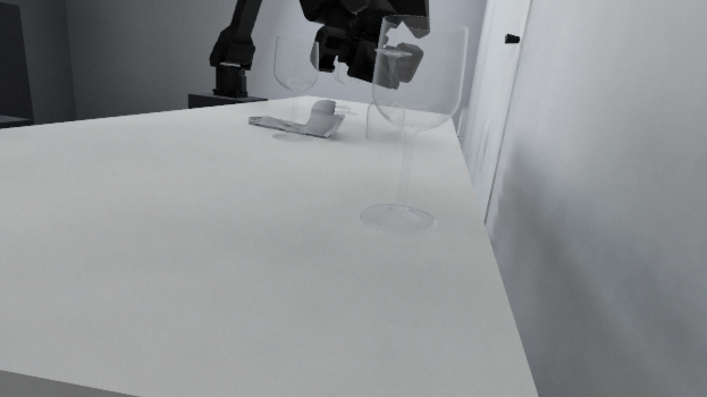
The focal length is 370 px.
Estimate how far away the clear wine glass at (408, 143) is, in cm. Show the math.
Physical size ≈ 13.2 cm
Edge pixels: (396, 234), (427, 17)
Size in the image = √((427 - 396)² + (234 - 17)²) = 219 px
Depth = focal length · physical size / size in the image = 370 · 13.2 / 219 = 22.3 cm
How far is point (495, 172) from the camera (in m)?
1.276
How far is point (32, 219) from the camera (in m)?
0.198
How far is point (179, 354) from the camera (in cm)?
12.2
